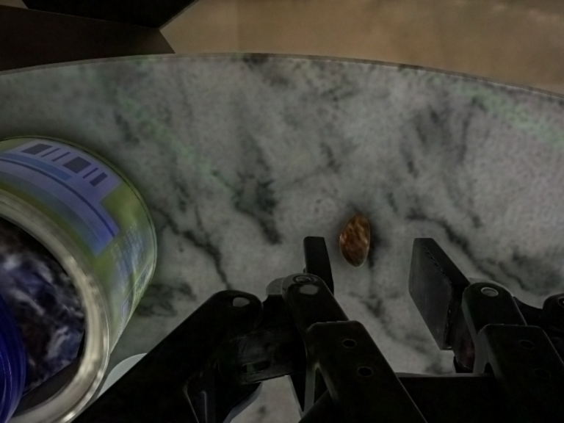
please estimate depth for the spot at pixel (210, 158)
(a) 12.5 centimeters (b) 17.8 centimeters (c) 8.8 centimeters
b
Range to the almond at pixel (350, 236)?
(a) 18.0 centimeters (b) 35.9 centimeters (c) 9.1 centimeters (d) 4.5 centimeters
a
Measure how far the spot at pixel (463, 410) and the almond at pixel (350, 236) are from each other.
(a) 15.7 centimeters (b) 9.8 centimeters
b
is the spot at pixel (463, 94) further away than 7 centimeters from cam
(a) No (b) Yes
b
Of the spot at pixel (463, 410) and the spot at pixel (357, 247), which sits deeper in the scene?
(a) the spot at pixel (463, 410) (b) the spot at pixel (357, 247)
b
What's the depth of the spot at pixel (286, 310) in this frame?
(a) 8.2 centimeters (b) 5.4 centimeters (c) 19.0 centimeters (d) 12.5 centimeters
d
